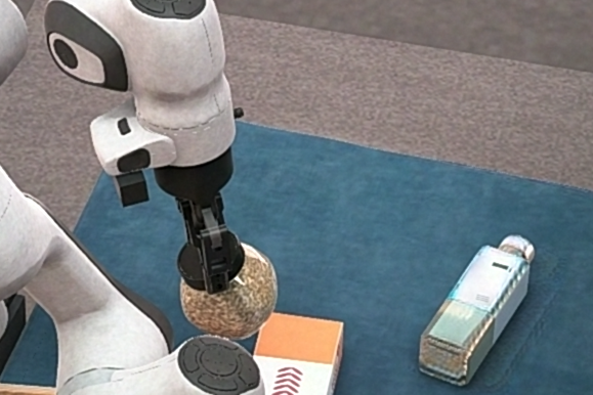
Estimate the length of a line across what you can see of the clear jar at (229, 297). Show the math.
Actual span ≈ 9.6 cm
Edge pixels: (190, 322), (274, 270)
Span in pixels = √((274 - 190)² + (322 - 270)²) = 99 px
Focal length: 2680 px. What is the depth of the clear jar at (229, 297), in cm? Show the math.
Distance from the camera = focal length · actual span / span in pixels = 2680 · 9.6 / 99 = 259.9 cm
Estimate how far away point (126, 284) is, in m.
2.924
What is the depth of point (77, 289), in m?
2.279
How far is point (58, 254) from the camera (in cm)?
224.1
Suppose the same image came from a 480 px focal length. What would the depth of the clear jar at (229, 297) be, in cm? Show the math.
Distance from the camera = focal length · actual span / span in pixels = 480 · 9.6 / 99 = 46.5 cm
